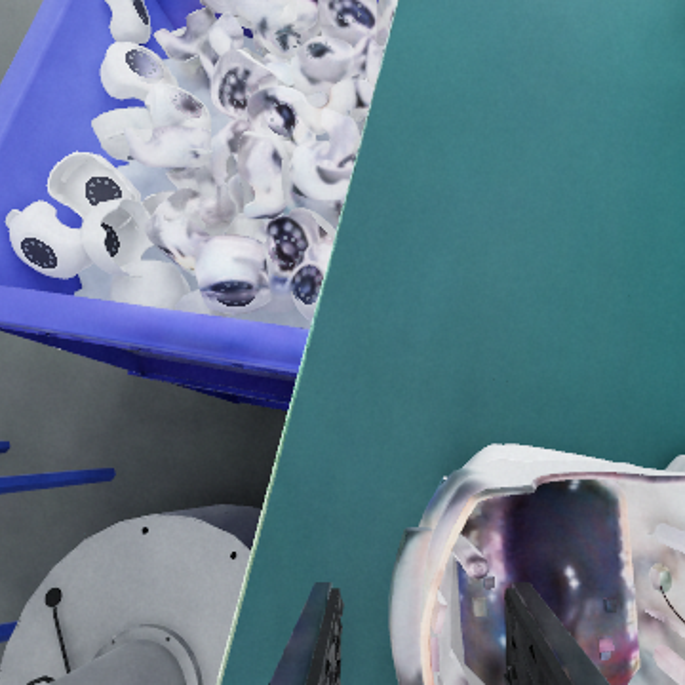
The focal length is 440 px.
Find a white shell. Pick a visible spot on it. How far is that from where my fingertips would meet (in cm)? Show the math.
Where the fingertips would meet: at (422, 636), depth ≈ 10.0 cm
White shell: at (265, 158), depth ≈ 42.2 cm
Ahead = object depth − fingertip depth = 42.2 − 10.0 = 32.2 cm
Right of the fingertips ≈ -12.5 cm
Down from the fingertips ≈ -24.4 cm
Total distance = √(ahead² + right² + down²) = √(32.2² + (-12.5)² + (-24.4)²) = 42.3 cm
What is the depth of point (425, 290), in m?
0.240
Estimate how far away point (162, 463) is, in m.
1.037
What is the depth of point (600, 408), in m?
0.209
